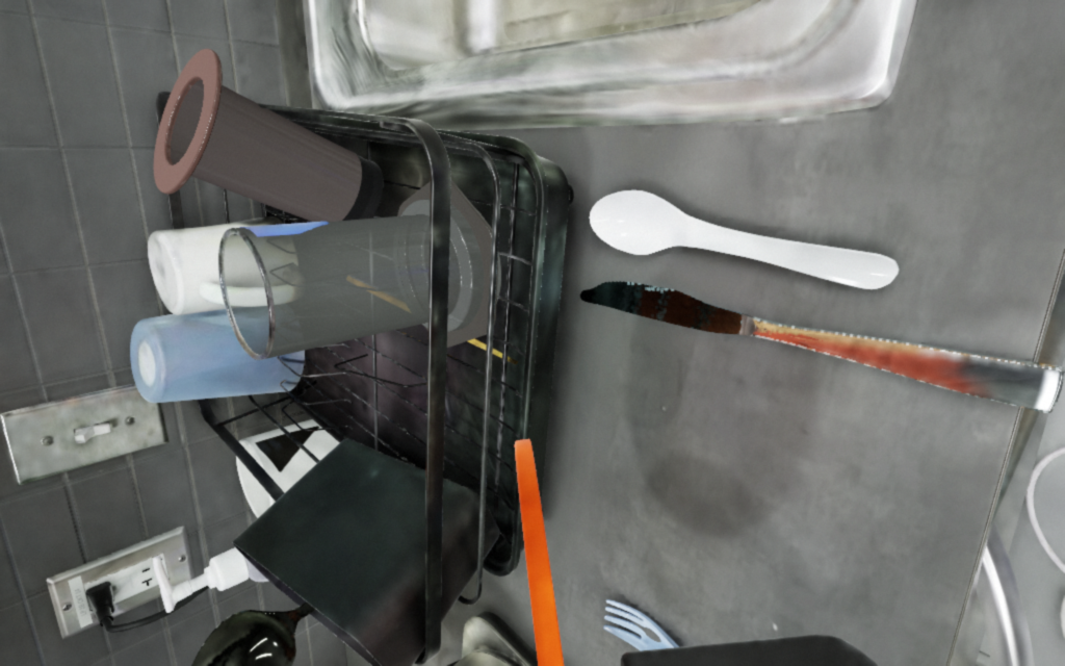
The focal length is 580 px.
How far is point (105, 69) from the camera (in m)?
0.482
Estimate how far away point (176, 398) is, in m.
0.488
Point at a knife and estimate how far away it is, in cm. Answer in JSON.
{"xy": [1029, 393], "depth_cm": 20.9}
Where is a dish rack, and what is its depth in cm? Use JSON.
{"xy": [440, 216], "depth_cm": 24.2}
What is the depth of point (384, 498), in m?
0.372
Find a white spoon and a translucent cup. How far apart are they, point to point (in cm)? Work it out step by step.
White spoon: pixel (635, 216), depth ≈ 31.3 cm
Translucent cup: pixel (373, 295), depth ≈ 29.0 cm
Gap across the image ≈ 14.3 cm
Depth gap = 31.3 - 29.0 = 2.3 cm
Distance = √(gap across the image² + depth gap²) = √(14.3² + 2.3²) = 14.5 cm
